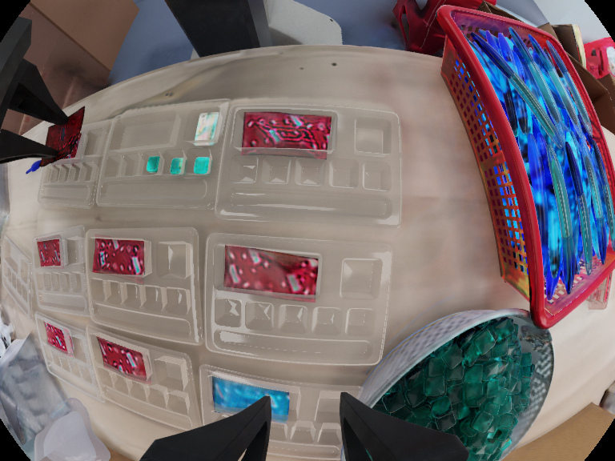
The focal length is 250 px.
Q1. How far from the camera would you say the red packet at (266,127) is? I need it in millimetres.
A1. ~193 mm

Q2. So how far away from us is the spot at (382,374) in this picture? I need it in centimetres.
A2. ~17.0 cm

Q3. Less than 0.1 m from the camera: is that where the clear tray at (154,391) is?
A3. no

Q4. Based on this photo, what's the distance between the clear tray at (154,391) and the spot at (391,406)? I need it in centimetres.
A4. ~24.0 cm

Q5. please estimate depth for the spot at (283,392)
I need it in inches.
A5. ~7.6 in

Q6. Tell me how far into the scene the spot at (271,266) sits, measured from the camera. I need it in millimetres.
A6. ~192 mm

